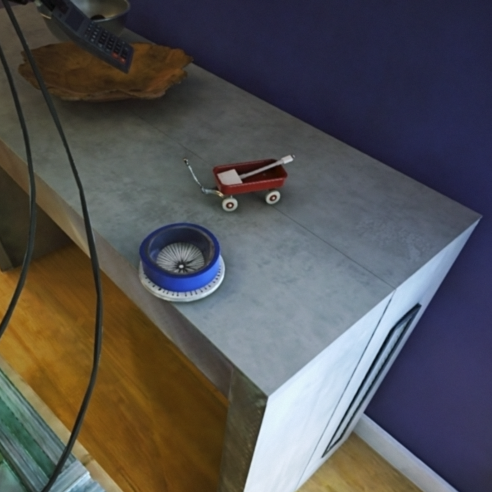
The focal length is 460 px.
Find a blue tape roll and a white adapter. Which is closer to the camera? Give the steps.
Blue tape roll: pixel (173, 232), depth ≈ 56.9 cm
White adapter: pixel (229, 176), depth ≈ 63.5 cm
Compare the depths: 56.9 < 63.5
Closer: blue tape roll
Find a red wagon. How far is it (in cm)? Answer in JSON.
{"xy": [249, 184], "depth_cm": 61.6}
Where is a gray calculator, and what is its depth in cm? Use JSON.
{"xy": [114, 57], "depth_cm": 77.1}
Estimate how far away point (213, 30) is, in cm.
91.6
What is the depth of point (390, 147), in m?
0.757
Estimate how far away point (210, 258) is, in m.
0.531
